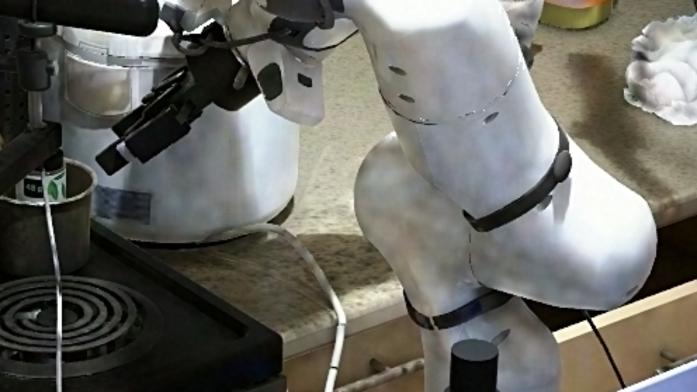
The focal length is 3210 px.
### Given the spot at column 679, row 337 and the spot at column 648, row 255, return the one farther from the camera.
the spot at column 679, row 337

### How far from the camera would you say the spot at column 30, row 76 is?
About 2.40 m from the camera.

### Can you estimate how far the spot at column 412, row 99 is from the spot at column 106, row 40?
Around 0.69 m.

